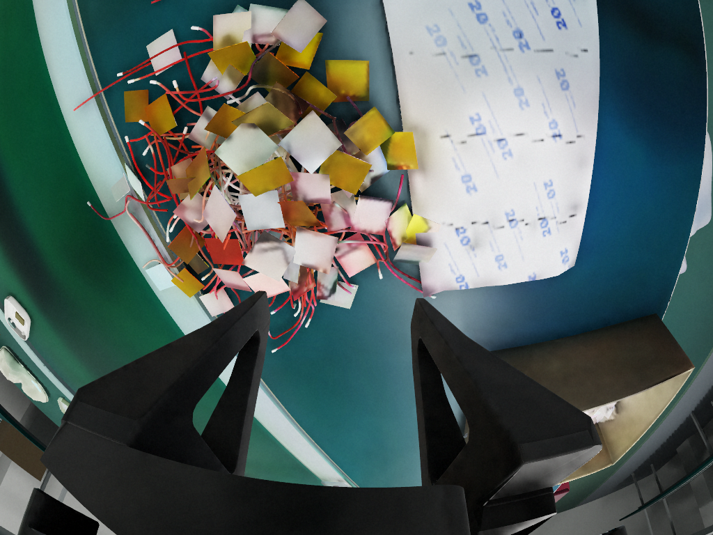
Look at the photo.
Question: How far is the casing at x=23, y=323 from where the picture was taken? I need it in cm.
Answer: 29.4 centimetres

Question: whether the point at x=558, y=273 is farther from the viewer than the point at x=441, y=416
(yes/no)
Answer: yes

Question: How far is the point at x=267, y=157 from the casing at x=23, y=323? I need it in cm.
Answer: 50.9 centimetres

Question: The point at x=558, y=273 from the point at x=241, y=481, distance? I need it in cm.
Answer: 23.3 centimetres

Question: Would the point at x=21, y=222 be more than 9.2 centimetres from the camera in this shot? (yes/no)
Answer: yes

